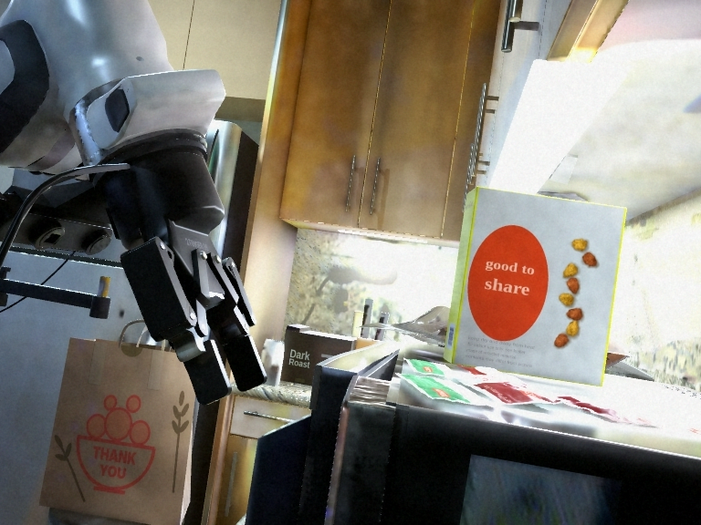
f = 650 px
Query: Quick one: the sachet at (514, 390) nearer the lens than the brown paper bag at (142, 467)? True or false?
Result: true
Query: What is the depth value of the spot at pixel (21, 264)? A rough figure will do.
Result: 2.1 metres
Query: Can you measure the spot at pixel (78, 399) to the sachet at (514, 390)? A rough figure will do.
Result: 1.2 metres
Query: Say the depth of the cabinet door at (417, 167). A rough figure will do.
Result: 2.3 metres
Query: Check the photo: how much farther is the spot at pixel (354, 153) than the spot at pixel (78, 399)? A rough figure will do.
Result: 1.0 metres
